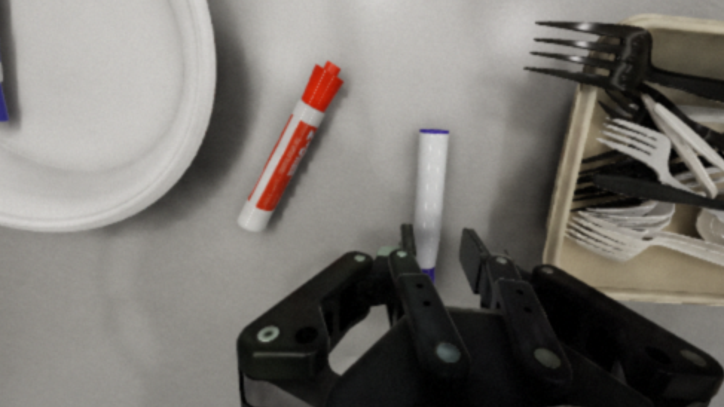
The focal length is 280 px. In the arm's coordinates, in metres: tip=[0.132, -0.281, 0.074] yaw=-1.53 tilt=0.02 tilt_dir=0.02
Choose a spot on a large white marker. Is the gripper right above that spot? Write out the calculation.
Large white marker: pixel (431, 199)
Where the gripper would land: (432, 231)
Offset right in the picture ≈ -0.003 m
Offset up in the picture ≈ 0.022 m
Picture right, in the arm's axes = (cos(yaw), sin(yaw)) = (cos(-1.53), sin(-1.53)) = (0.041, -0.999)
Picture up, in the arm's axes = (-sin(yaw), cos(yaw)) = (0.999, 0.041)
Move = offset right × picture right + offset up × picture up = -0.003 × (0.041, -0.999) + 0.022 × (0.999, 0.041) = (0.022, 0.004) m
Goal = tip + move = (0.132, -0.281) + (0.022, 0.004) = (0.154, -0.277) m
Length of the move = √(0.022² + 0.004²) = 0.022 m
Lined up (within 0.02 m)? 0.022 ≥ 0.02, so no
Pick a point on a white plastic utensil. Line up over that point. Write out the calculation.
White plastic utensil: pixel (696, 165)
Where the gripper would land: (432, 231)
Offset right in the picture ≈ 0.164 m
Offset up in the picture ≈ 0.059 m
Picture right, in the arm's axes = (cos(yaw), sin(yaw)) = (cos(-1.53), sin(-1.53)) = (0.041, -0.999)
Picture up, in the arm's axes = (-sin(yaw), cos(yaw)) = (0.999, 0.041)
Move = offset right × picture right + offset up × picture up = 0.164 × (0.041, -0.999) + 0.059 × (0.999, 0.041) = (0.066, -0.161) m
Goal = tip + move = (0.132, -0.281) + (0.066, -0.161) = (0.198, -0.442) m
Length of the move = √(0.066² + (-0.161)²) = 0.174 m
Already lined up (within 0.02 m)? 0.174 ≥ 0.02, so no
